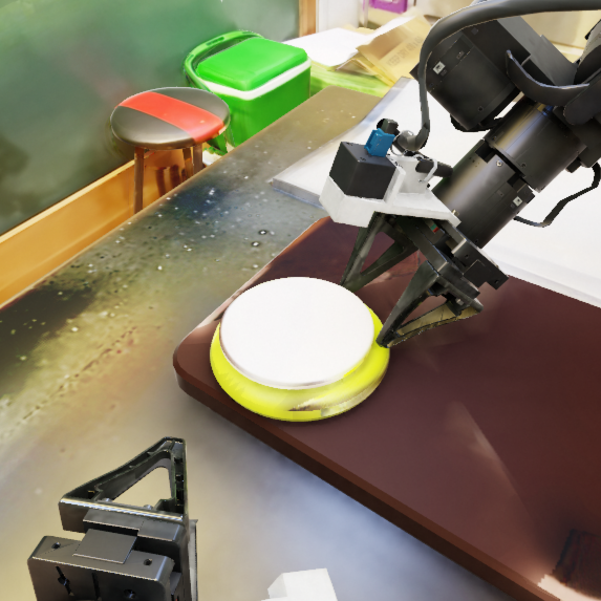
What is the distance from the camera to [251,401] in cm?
44.4

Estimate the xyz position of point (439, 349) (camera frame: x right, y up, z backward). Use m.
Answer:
(0.110, -0.039, -0.496)

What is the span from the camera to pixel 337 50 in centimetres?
200.9

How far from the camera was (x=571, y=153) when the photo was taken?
422mm

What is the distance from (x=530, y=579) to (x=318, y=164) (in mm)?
559

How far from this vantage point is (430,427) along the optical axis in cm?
44.1

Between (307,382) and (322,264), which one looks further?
(322,264)

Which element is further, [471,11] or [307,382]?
[307,382]

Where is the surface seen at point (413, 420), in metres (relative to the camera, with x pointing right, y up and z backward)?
(0.080, -0.084, -0.446)

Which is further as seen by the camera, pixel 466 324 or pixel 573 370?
pixel 466 324

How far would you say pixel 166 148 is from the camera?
1.478m

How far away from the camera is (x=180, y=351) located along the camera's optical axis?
499mm

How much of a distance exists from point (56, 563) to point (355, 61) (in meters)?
2.006

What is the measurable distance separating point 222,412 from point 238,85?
137.1 centimetres

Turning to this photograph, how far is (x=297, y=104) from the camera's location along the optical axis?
1.871 meters

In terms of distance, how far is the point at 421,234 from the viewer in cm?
43.9

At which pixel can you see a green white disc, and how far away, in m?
[320,330], 0.470 m

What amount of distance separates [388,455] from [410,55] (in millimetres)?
1831
